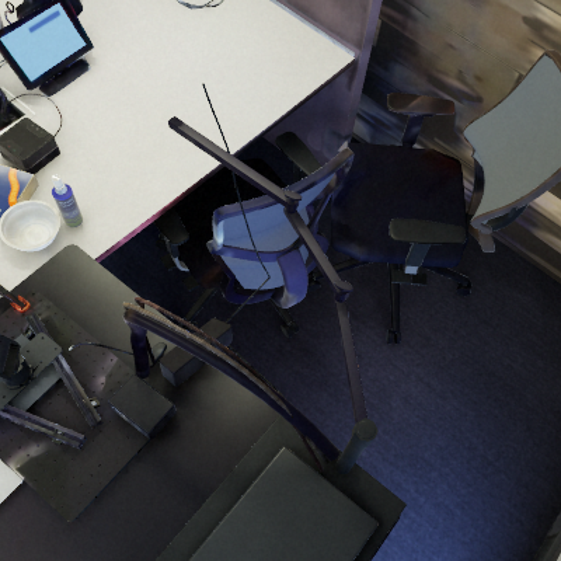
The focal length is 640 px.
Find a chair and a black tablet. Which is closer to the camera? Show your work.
Chair: pixel (370, 204), depth ≈ 224.1 cm
Black tablet: pixel (52, 59), depth ≈ 194.6 cm
Comparison: 194.6 < 224.1
Answer: black tablet
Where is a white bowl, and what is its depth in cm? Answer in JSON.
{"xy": [42, 223], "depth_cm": 176.0}
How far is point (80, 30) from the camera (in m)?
1.992
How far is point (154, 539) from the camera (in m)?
1.287
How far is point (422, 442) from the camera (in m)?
2.362
